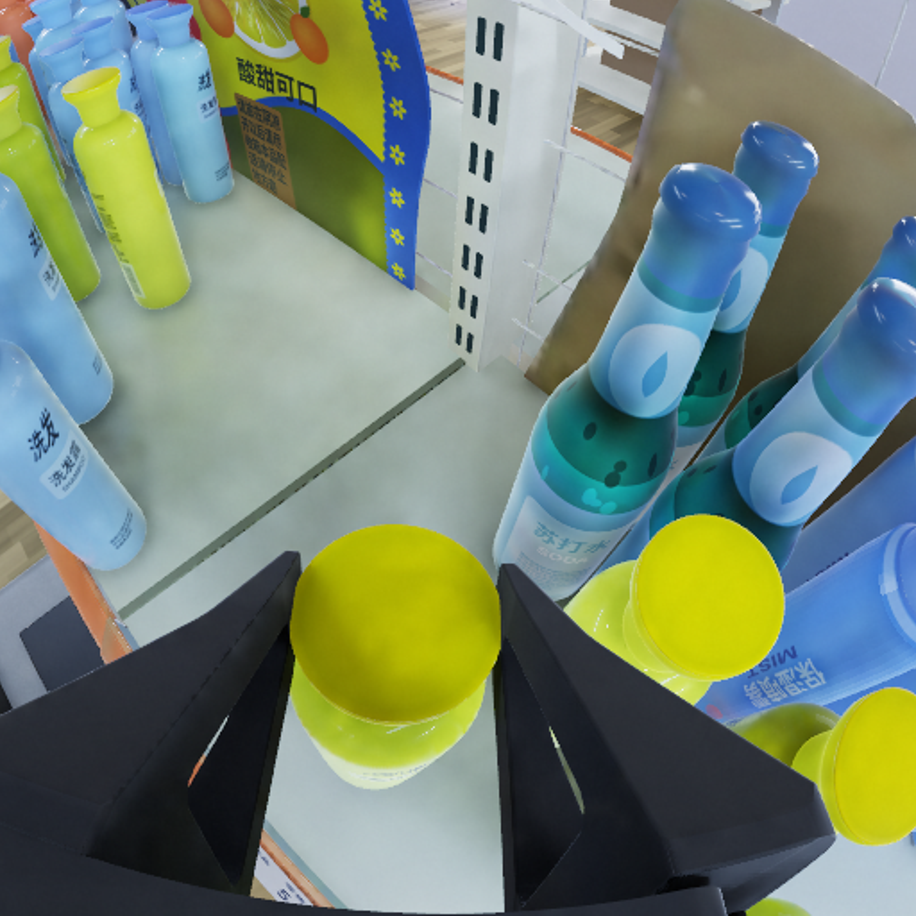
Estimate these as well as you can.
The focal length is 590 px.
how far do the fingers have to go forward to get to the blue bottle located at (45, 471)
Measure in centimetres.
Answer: 9.7 centimeters
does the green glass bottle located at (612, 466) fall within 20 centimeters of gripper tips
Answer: yes
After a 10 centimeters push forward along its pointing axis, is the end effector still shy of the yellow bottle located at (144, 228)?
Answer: yes
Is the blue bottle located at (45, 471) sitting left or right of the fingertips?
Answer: left
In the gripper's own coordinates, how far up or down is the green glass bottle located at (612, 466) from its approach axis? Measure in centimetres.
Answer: down 1.8 centimeters
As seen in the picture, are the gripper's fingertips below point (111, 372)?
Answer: yes
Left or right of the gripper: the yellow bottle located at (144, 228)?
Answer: left
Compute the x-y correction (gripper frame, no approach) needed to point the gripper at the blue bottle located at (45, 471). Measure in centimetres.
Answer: left 15.7 centimeters, down 4.4 centimeters
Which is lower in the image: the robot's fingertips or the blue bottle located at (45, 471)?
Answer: the robot's fingertips
